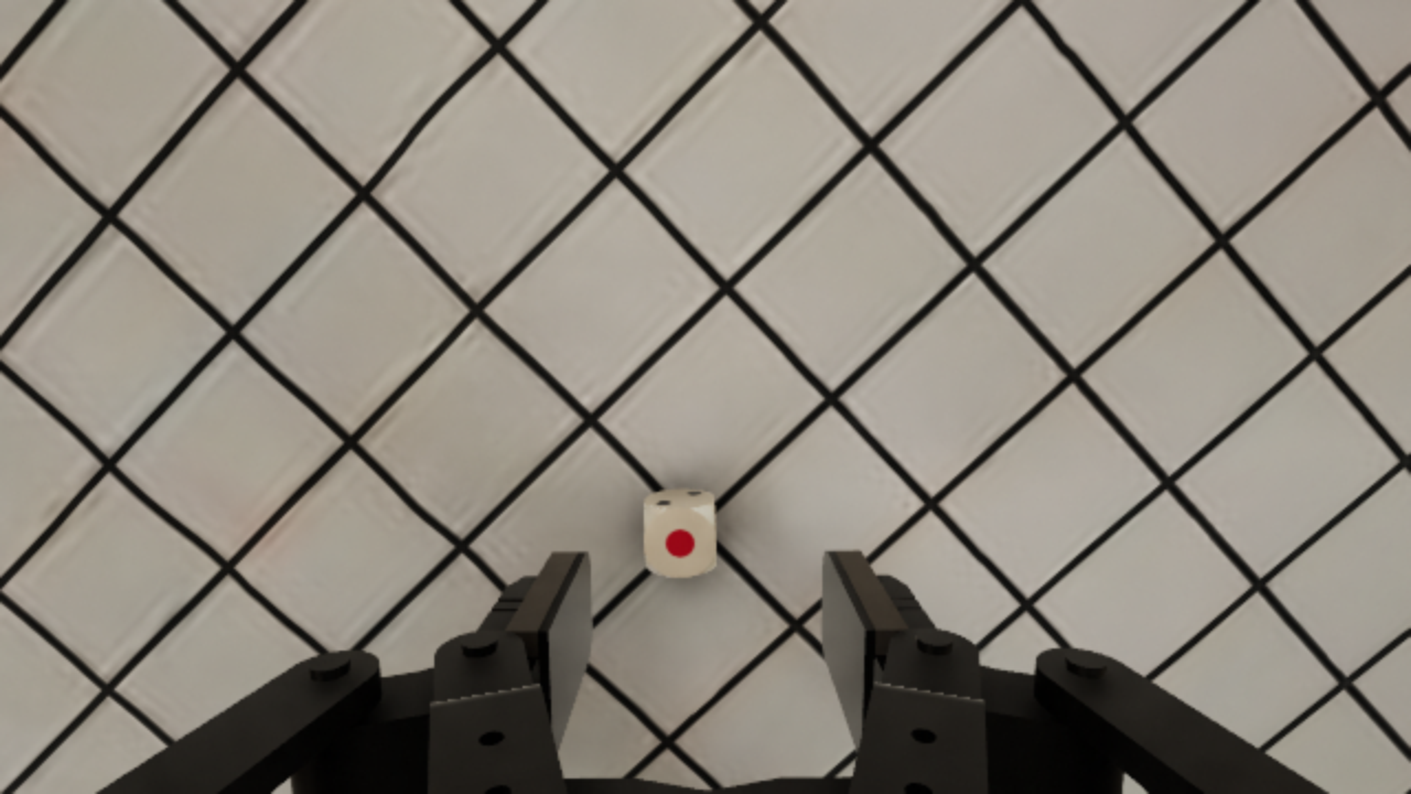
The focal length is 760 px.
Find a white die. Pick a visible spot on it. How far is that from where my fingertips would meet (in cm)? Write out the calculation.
Where the fingertips would meet: at (706, 606), depth ~ 14.8 cm
White die: at (686, 514), depth ~ 17.6 cm
Forward = object depth - fingertip depth = 17.6 - 14.8 = 2.8 cm
Right of the fingertips ~ -0.5 cm
Down from the fingertips ~ -1.3 cm
Distance = sqrt(forward**2 + right**2 + down**2) = sqrt(2.8**2 + (-0.5)**2 + (-1.3)**2) = 3.1 cm
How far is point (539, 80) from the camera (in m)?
0.176
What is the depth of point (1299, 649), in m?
0.202
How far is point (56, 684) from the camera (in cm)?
20.0
